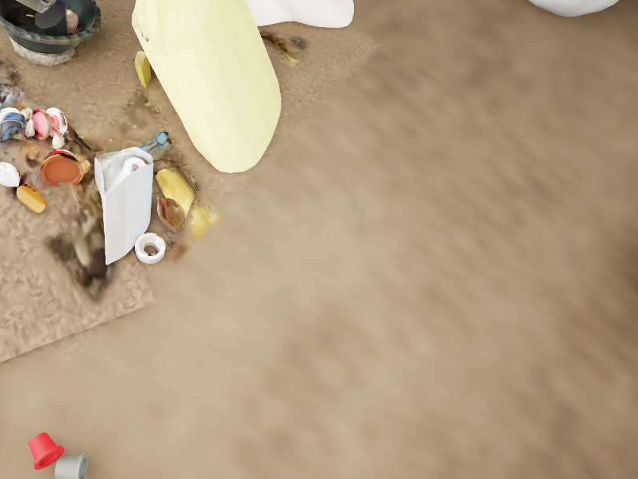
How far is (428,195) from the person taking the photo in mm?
1878

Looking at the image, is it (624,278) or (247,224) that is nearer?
(247,224)

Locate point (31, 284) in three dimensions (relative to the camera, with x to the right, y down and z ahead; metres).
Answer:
(-0.696, 0.109, 1.397)

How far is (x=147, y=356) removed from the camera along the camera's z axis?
4.656 feet

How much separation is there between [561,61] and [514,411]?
1.44 m

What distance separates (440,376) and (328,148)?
29.91 inches

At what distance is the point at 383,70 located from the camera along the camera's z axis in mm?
2089

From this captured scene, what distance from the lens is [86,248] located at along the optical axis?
1477 mm

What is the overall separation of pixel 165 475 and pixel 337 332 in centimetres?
55.6

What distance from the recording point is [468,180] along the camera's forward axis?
194.9 centimetres

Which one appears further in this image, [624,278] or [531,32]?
[531,32]

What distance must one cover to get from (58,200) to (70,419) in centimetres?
54.6

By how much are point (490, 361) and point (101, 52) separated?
147.6 centimetres

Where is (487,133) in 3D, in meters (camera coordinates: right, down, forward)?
(0.578, -0.363, 2.072)

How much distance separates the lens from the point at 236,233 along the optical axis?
5.378 feet

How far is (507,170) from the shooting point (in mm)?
2015

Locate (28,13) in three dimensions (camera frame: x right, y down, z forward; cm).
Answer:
(-87.9, -68.2, 175.4)

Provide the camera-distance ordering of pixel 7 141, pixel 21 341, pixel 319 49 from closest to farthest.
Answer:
pixel 21 341 < pixel 7 141 < pixel 319 49

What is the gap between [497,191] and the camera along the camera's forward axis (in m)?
1.96

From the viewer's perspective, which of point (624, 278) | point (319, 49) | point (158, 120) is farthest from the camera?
point (319, 49)

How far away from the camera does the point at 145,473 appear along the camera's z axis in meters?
1.30

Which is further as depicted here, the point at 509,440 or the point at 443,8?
the point at 443,8

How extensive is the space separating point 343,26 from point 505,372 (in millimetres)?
1299
